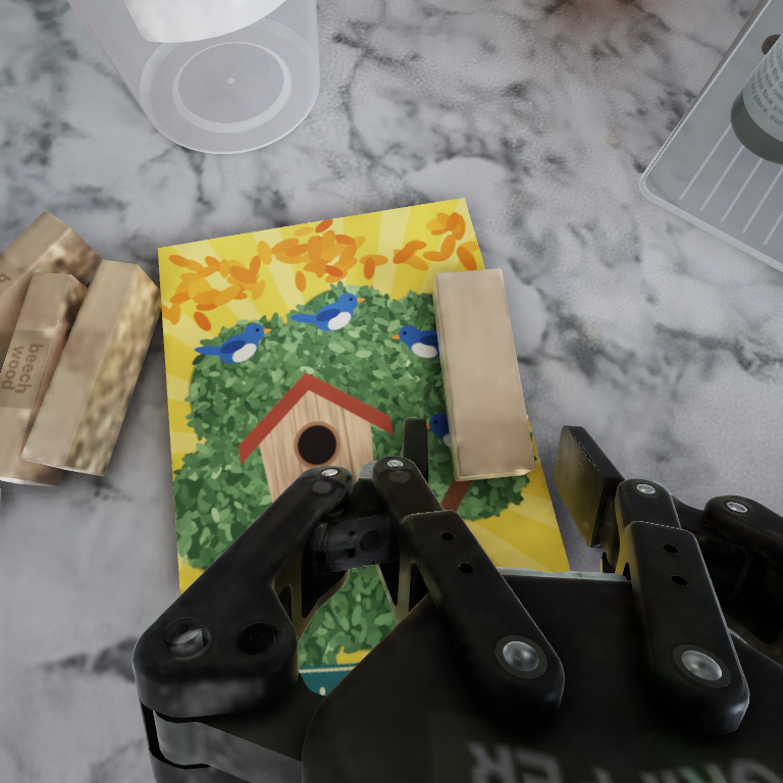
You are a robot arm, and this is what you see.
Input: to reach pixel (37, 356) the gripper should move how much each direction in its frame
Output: Left by 15.5 cm, up by 2.8 cm and forward by 0.6 cm
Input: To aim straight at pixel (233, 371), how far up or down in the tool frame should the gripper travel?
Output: Up by 1.8 cm
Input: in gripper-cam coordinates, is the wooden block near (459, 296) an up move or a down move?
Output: Up
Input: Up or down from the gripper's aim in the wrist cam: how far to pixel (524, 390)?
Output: Up by 0.9 cm
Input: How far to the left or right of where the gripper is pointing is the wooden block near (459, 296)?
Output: Left by 0.9 cm
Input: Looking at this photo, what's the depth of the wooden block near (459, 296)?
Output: 17.8 cm
